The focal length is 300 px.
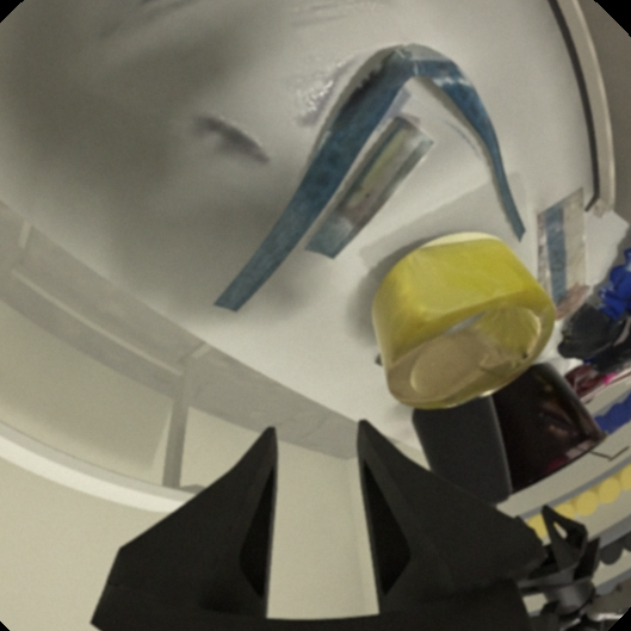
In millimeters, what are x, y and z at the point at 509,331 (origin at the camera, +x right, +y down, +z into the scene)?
(121, 9, 157)

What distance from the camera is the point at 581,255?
0.146m

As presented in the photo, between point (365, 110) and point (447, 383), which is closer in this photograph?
point (365, 110)

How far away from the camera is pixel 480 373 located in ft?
0.535

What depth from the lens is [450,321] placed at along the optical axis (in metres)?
0.114

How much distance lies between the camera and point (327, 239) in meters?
0.130

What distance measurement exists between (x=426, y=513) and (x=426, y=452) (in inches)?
8.41

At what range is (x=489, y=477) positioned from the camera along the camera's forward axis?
0.579ft

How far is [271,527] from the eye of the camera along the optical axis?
0.081 m

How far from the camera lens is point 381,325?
0.481 feet

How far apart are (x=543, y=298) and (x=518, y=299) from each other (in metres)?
0.018

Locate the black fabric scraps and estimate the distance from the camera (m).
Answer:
(588, 328), 0.181 m

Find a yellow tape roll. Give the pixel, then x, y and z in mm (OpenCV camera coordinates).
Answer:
(477, 363), at (104, 30, 168)

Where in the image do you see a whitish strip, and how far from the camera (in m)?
(565, 280), 0.163 m

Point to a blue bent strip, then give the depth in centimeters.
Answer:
[341,144], 9.9 centimeters

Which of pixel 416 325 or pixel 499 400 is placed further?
pixel 499 400

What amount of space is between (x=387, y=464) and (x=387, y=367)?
0.070 metres

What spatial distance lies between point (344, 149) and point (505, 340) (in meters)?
0.146

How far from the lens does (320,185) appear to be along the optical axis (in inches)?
4.37

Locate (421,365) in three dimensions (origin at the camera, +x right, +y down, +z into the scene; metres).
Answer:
(0.064, 0.030, 0.169)

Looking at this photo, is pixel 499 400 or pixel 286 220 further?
pixel 499 400
